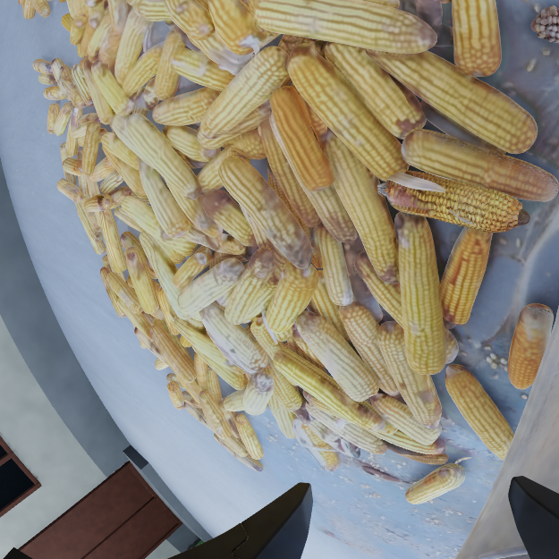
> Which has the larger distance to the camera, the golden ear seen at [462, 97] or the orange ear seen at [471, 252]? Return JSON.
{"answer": "orange ear"}
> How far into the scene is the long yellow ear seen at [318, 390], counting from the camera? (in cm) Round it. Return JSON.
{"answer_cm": 67}
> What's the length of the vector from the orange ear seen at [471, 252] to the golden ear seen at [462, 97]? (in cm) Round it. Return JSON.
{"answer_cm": 17}
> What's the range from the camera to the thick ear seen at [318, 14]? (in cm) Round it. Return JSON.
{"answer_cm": 35}
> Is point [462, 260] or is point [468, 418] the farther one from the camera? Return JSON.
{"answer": "point [468, 418]"}
